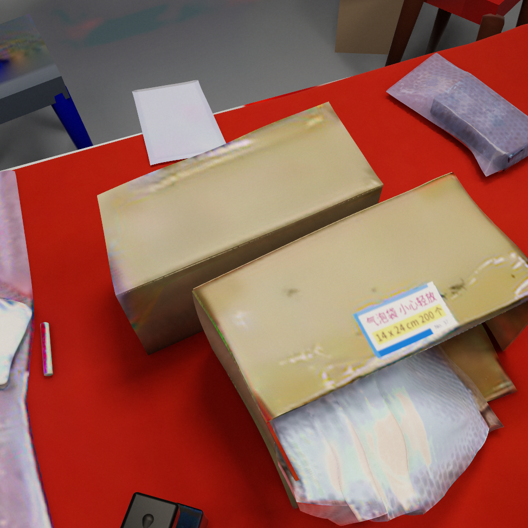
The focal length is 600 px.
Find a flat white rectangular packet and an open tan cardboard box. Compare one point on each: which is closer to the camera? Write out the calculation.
Flat white rectangular packet: pixel (174, 115), depth: about 98.5 cm
Open tan cardboard box: pixel (355, 279), depth: about 63.3 cm
Comparison: 63.3 < 98.5
Closer: open tan cardboard box
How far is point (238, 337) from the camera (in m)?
0.612
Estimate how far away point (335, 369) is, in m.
0.591
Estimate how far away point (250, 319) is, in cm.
62.0
